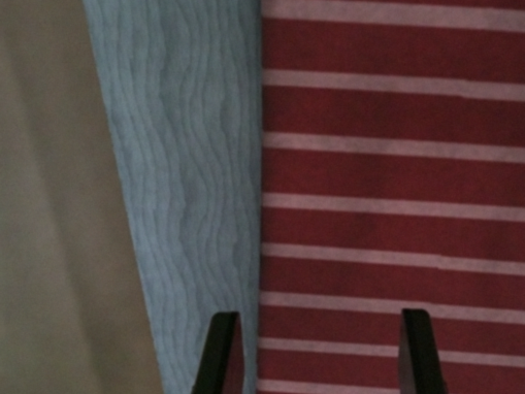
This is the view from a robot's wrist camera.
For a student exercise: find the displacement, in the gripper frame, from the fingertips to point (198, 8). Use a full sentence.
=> For the jaws to reach point (198, 8), they need to travel 1.7 in left, 2.2 in up and 4.1 in forward.
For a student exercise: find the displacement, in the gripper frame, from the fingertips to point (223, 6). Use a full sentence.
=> For the jaws to reach point (223, 6), they need to travel 1.4 in left, 2.2 in up and 4.1 in forward.
